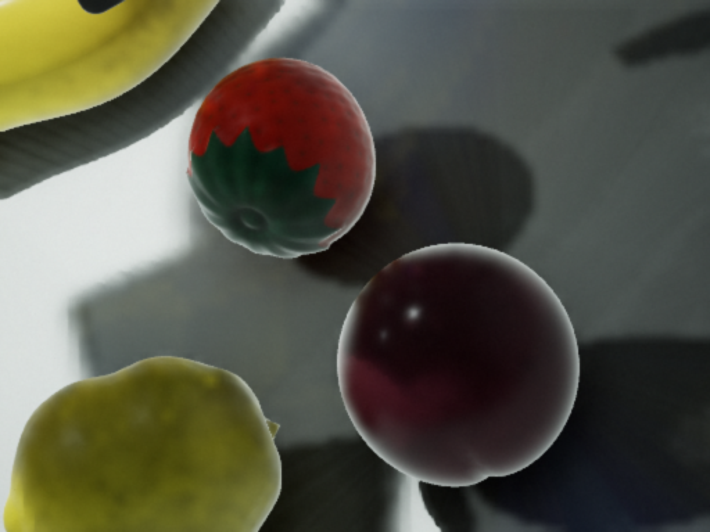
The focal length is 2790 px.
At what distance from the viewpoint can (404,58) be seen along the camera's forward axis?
2.290 ft

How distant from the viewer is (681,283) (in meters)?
0.618

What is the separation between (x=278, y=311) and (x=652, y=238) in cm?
9.2

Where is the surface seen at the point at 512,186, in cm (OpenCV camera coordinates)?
(3.7, -1.9, 65.6)

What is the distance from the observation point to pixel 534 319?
57.6 cm

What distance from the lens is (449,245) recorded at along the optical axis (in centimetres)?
58.8

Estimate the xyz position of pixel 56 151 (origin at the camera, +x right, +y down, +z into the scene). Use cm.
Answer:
(-7.8, -3.0, 72.7)

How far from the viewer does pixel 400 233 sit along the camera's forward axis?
26.01 inches

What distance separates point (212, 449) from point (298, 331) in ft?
0.235

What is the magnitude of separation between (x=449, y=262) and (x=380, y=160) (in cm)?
10.3

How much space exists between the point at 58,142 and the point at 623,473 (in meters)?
0.207

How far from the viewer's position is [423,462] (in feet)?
1.898

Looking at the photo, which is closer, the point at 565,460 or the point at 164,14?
the point at 565,460

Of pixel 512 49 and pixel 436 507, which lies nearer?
pixel 436 507

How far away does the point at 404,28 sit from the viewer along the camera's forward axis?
705 mm

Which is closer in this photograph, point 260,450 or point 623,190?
point 260,450

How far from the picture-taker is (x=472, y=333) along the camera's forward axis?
1.867 ft

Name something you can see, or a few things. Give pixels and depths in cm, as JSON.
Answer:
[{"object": "dark purple plum", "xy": [440, 376], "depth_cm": 56.8}, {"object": "small red fruit", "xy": [296, 123], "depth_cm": 64.0}]
